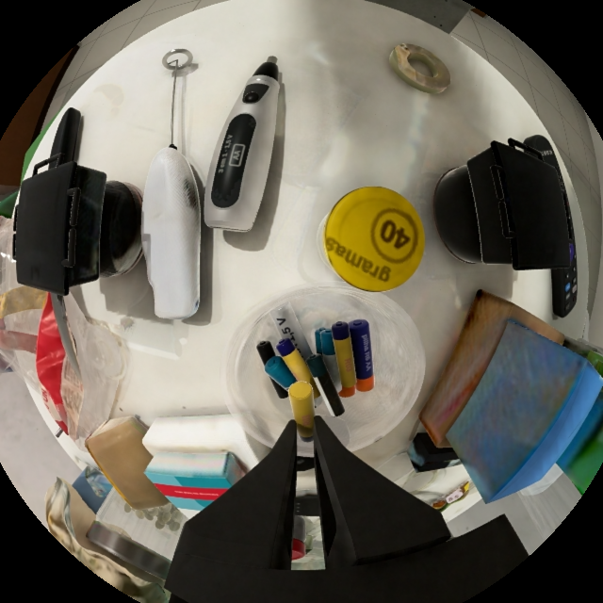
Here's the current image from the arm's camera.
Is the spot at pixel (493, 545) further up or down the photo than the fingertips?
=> down
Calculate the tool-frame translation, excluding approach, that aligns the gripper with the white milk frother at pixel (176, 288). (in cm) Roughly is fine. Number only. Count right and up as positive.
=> (-7, 6)
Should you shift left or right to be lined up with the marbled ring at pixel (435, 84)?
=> right
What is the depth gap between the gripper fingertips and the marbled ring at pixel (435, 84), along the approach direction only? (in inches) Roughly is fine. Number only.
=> 2
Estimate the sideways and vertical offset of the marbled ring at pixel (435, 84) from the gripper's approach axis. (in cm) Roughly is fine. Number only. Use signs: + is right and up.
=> (10, 21)
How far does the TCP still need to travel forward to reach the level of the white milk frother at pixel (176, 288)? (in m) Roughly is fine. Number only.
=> 0.03
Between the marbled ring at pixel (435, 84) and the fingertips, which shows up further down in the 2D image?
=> the fingertips
